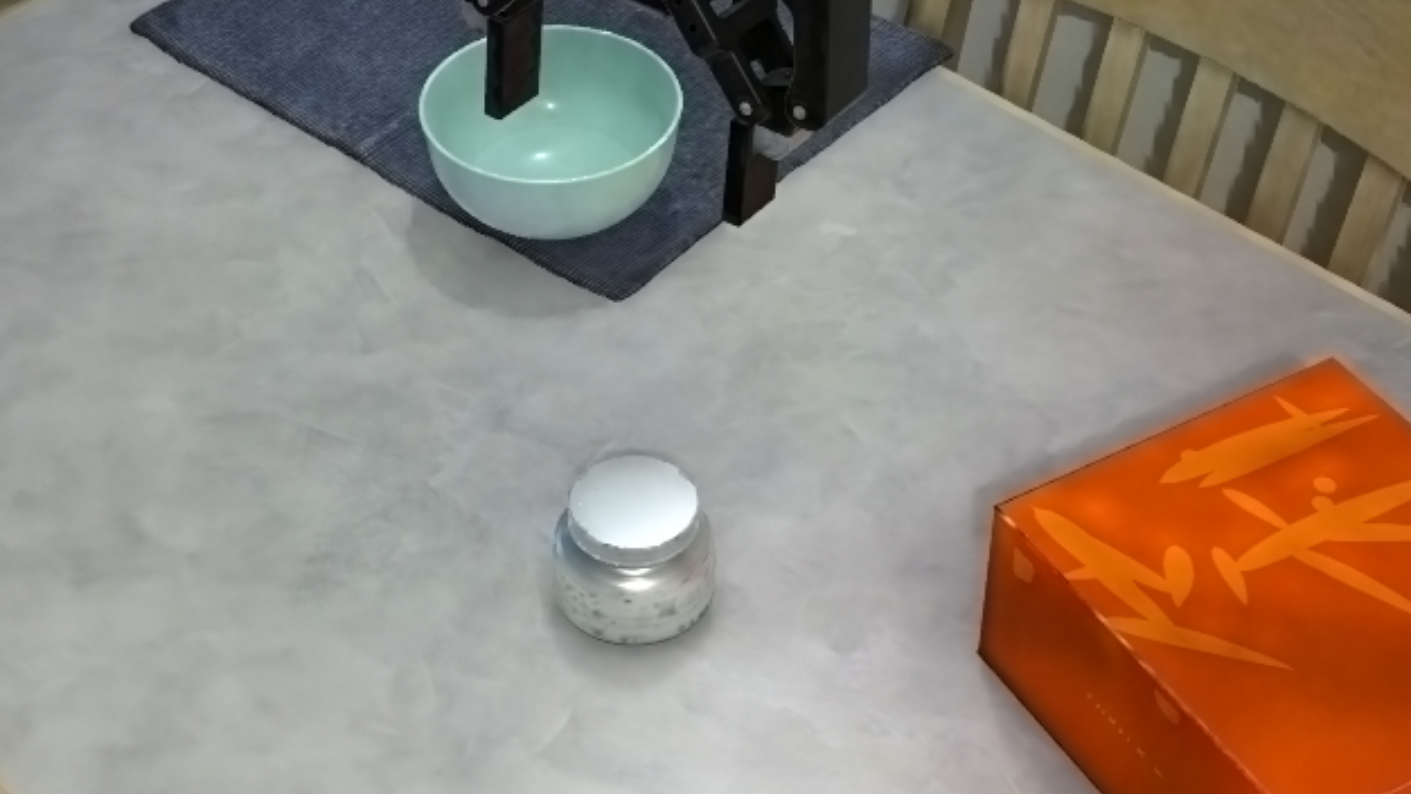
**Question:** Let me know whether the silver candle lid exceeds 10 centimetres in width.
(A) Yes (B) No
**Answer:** (B)

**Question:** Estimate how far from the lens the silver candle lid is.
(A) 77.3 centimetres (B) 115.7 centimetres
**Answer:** (B)

